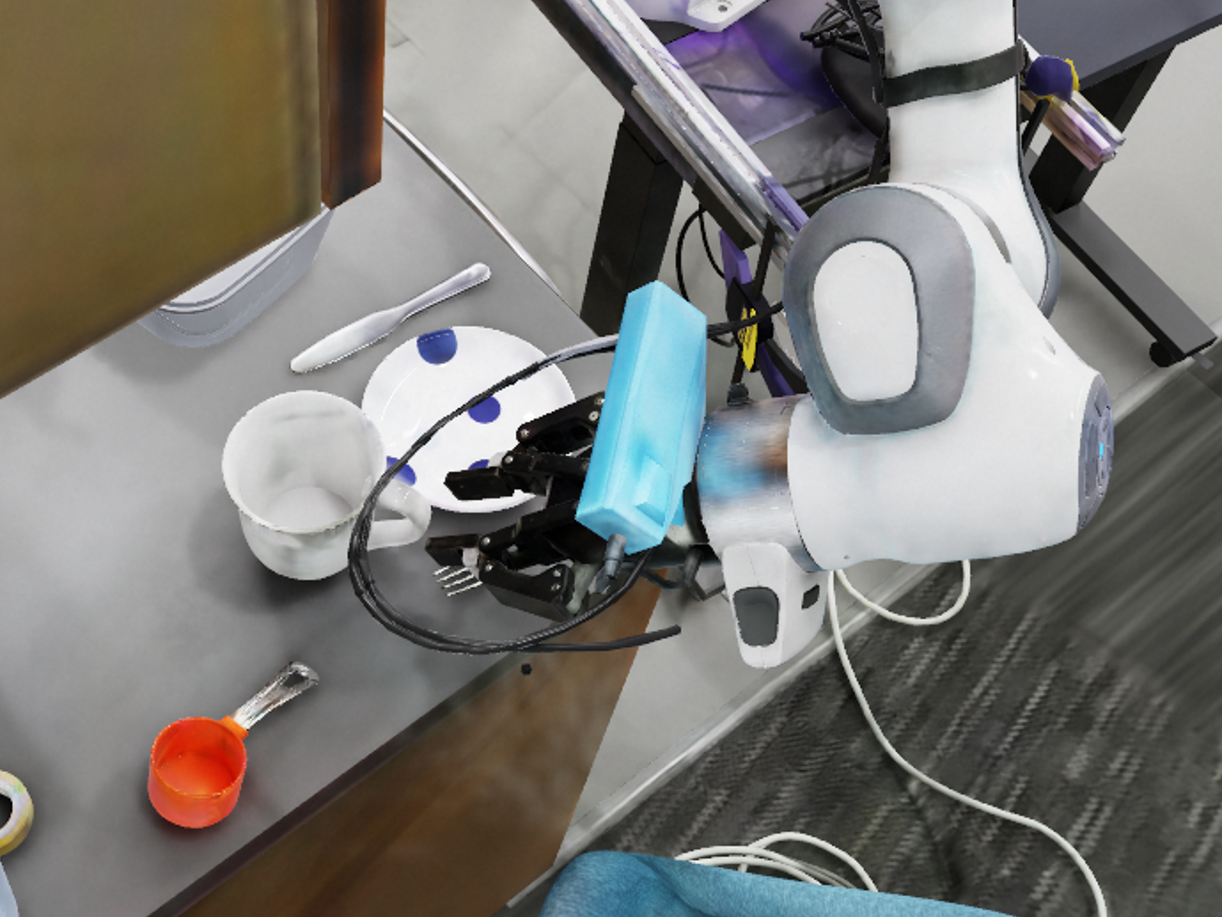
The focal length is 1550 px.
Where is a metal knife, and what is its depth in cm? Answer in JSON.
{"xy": [316, 353], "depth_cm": 103.2}
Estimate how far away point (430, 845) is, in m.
1.24
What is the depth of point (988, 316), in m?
0.68
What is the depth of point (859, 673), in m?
1.87
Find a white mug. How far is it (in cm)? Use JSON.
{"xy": [272, 458], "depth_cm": 94.0}
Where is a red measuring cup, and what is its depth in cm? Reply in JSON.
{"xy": [203, 775], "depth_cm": 88.0}
